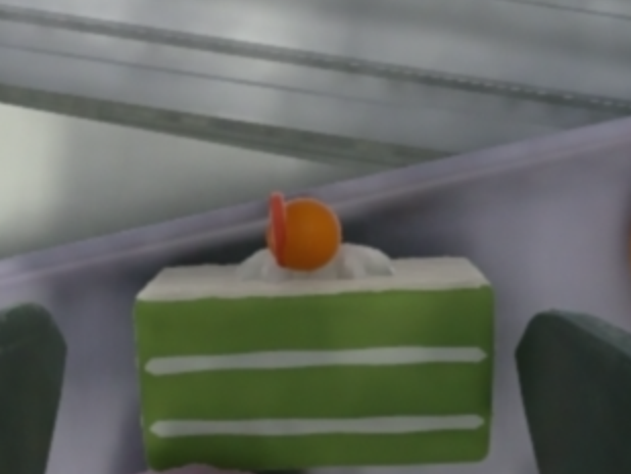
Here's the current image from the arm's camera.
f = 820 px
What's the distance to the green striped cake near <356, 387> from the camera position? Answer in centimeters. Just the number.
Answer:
14.9
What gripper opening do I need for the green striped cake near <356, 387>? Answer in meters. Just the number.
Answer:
0.064
